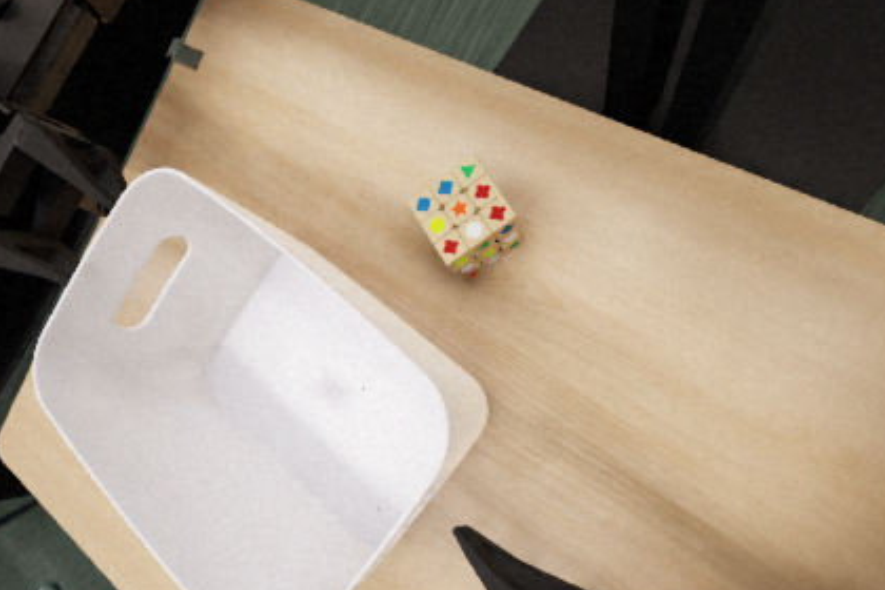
the white plastic bin maximum length	11.7 inches
the white plastic bin breadth	7.7 inches
the wooden puzzle cube physical width	2.2 inches
the wooden puzzle cube depth (from camera)	12.1 inches
